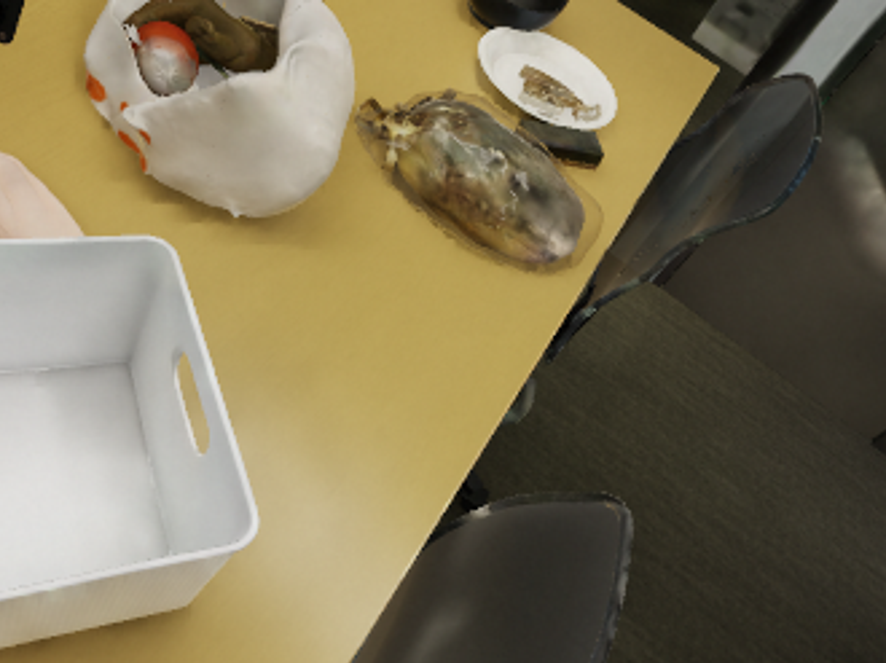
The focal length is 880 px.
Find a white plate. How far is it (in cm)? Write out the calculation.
Position in the image: (551, 55)
Endpoints: (478, 44), (614, 112)
Apparent span = sqrt((614 - 478)**2 + (112 - 44)**2) = 152 px
Real span ~ 23.2 cm
Depth = focal length * real span / apparent span = 880 * 23.2 / 152 = 134.3 cm
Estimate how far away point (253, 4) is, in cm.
112.4
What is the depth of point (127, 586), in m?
0.60
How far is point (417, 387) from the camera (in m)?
0.94
